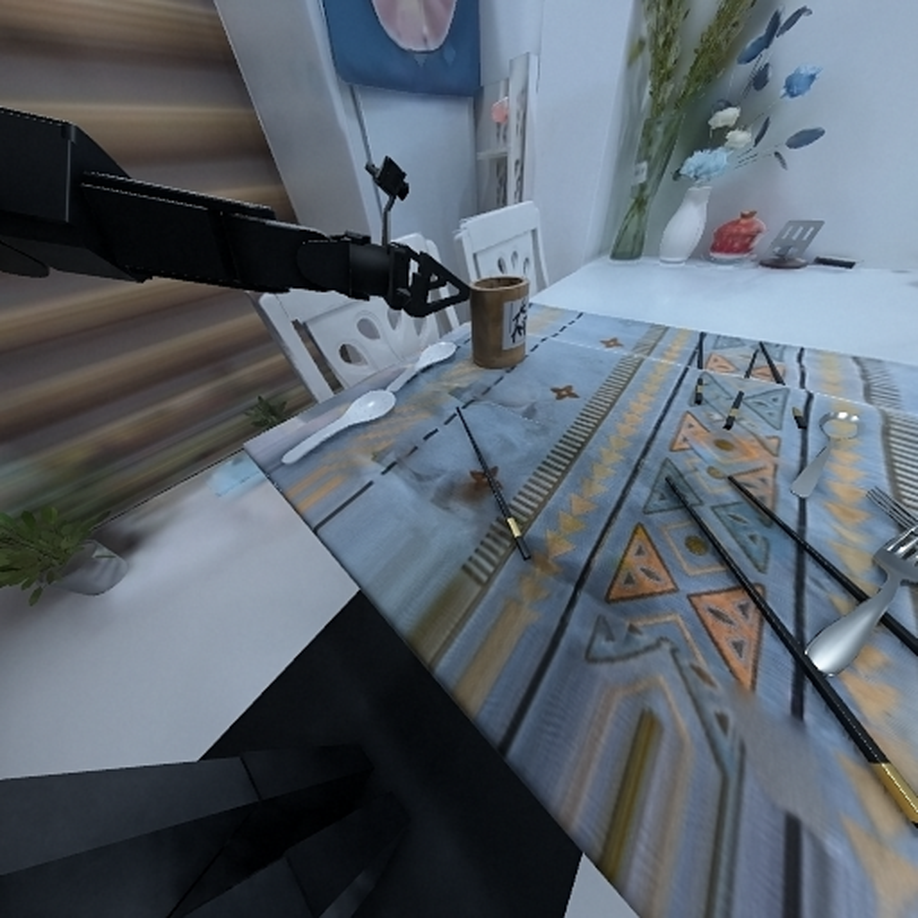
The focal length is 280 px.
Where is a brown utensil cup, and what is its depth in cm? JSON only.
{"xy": [510, 300], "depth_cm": 40.3}
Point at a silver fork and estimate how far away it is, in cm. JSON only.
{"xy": [831, 640], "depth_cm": 18.5}
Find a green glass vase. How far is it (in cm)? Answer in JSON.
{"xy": [632, 246], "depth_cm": 85.6}
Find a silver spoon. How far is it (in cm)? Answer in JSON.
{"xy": [813, 477], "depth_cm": 27.2}
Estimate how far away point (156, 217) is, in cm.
26.9
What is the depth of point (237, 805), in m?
0.239
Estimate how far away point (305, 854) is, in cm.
25.2
